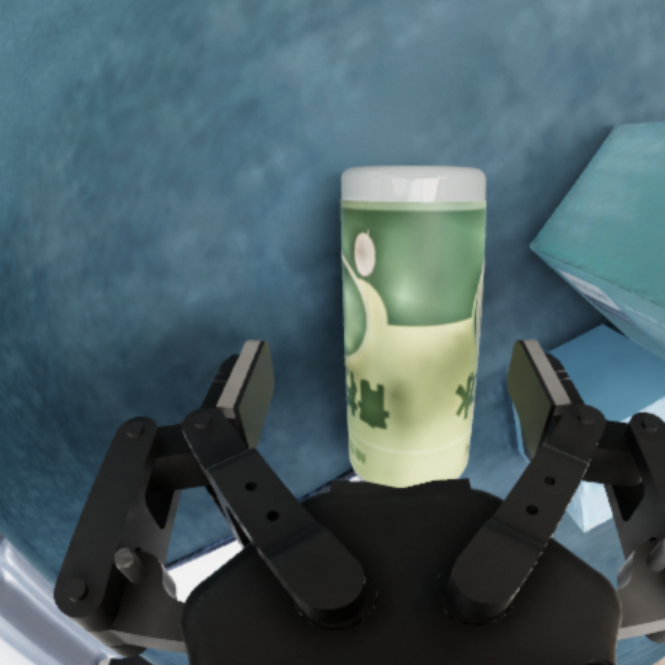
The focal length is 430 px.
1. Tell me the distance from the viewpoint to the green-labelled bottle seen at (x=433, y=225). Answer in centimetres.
14.3
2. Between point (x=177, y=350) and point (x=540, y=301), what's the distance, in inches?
8.0
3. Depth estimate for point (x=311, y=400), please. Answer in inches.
9.2
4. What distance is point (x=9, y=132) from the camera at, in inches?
6.9
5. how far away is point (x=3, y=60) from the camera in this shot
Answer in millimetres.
160
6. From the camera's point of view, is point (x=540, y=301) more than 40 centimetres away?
no
